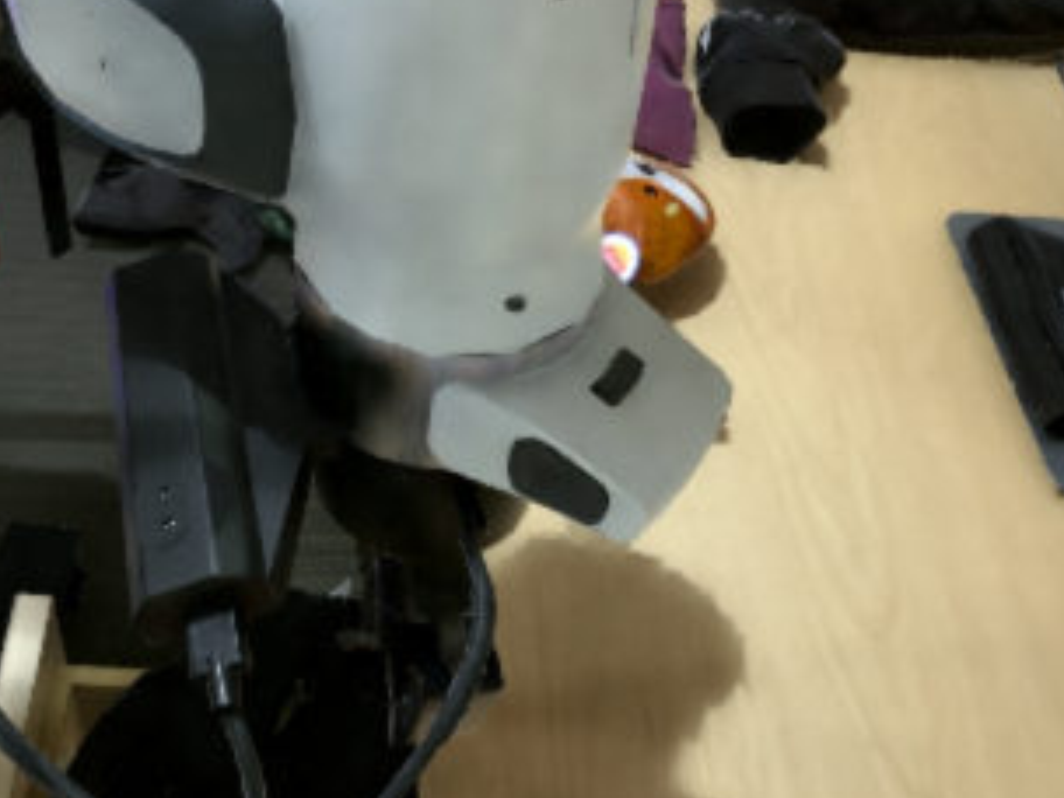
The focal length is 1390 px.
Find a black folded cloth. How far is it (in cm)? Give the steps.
Position in the image: (771, 106)
Endpoints: (693, 69), (822, 92)
Apparent size = sqrt((822 - 693)^2 + (92 - 69)^2) = 131 px
True size ≈ 9.2 cm
Depth = focal length * true size / apparent size = 1390 * 9.2 / 131 = 97.6 cm
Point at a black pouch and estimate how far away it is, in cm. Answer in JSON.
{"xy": [1044, 320], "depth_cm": 80.6}
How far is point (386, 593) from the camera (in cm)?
48.4
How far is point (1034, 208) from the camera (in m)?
0.933
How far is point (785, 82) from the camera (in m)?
0.900
